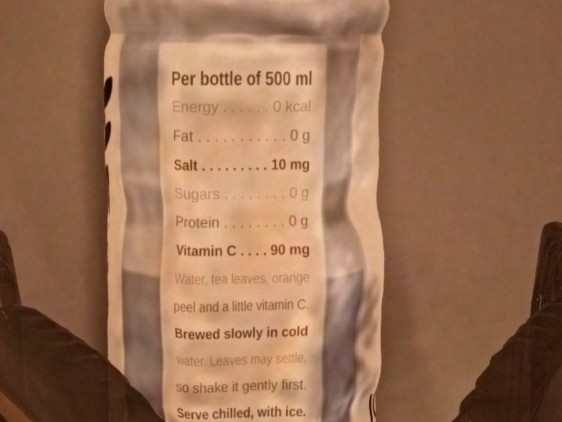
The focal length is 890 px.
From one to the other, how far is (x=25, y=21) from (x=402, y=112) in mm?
105

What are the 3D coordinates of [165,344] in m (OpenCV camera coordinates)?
(-0.024, 0.028, 0.184)

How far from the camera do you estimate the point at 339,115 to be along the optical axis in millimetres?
183

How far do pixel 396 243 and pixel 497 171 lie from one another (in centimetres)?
3.7

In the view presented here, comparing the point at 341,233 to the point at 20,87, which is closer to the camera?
the point at 341,233

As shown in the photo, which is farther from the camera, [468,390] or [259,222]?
[468,390]

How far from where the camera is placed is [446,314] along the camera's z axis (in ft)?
0.871

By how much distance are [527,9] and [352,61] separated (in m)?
0.093

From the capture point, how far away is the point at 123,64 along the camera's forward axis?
0.179m

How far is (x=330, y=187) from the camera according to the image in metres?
0.183

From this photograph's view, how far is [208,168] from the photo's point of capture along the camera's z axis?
0.175 m

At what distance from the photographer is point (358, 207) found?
0.641 feet

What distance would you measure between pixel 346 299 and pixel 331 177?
26 mm

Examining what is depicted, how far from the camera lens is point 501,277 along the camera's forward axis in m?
0.268

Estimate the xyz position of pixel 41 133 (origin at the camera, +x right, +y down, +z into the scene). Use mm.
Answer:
(-62, -20, 227)

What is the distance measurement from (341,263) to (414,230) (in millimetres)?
77

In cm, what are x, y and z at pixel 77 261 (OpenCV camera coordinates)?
(-5.4, 1.4, 23.5)

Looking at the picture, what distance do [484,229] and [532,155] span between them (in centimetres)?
2.6

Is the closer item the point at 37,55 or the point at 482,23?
the point at 37,55

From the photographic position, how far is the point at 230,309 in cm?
18.1

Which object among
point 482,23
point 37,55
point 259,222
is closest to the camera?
point 259,222

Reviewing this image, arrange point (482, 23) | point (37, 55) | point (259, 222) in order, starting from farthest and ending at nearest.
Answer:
point (482, 23)
point (37, 55)
point (259, 222)

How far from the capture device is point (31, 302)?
234mm
